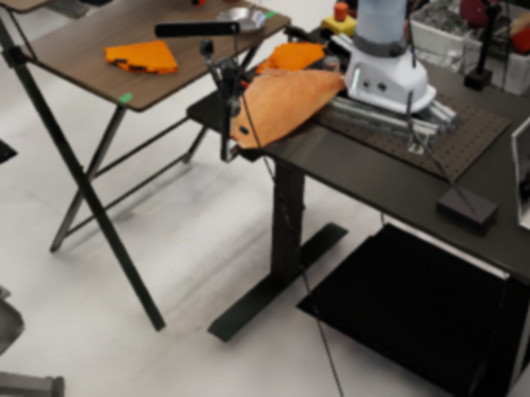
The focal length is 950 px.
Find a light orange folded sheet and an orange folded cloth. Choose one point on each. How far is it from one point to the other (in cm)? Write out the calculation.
Light orange folded sheet: pixel (277, 113), depth: about 219.6 cm
Orange folded cloth: pixel (116, 57), depth: about 249.2 cm
Gap in the image plane: about 47.4 cm
Depth gap = 249.2 - 219.6 = 29.6 cm
Distance = sqrt(gap in the image plane^2 + depth gap^2) = sqrt(47.4^2 + 29.6^2) = 55.9 cm
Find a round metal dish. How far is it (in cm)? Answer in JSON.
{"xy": [254, 16], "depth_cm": 275.6}
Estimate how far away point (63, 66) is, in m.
2.46
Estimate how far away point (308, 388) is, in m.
2.55
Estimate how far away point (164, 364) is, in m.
2.58
